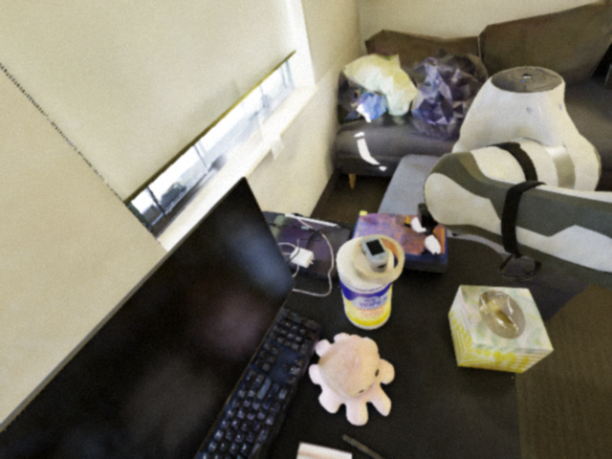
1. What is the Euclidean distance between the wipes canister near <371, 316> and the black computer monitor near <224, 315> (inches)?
approx. 12.1 inches
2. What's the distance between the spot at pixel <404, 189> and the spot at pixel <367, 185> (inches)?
approx. 29.7 inches
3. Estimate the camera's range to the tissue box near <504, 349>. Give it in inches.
approx. 18.0 inches
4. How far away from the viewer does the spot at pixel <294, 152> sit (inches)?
approx. 58.1 inches
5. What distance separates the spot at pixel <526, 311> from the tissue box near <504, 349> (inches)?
approx. 3.1 inches
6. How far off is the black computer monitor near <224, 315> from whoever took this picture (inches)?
approx. 18.1 inches
